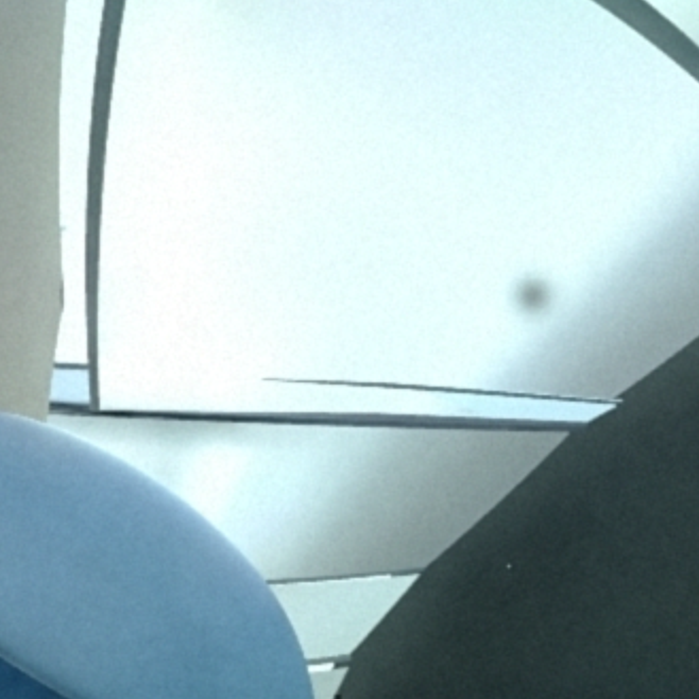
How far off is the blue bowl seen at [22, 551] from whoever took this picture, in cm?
4.7

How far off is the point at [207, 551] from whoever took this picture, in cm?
7.1

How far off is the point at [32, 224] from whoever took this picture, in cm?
51.9

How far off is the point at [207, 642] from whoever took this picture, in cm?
5.6

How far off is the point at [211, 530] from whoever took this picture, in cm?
7.9

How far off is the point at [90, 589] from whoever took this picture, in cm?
4.9

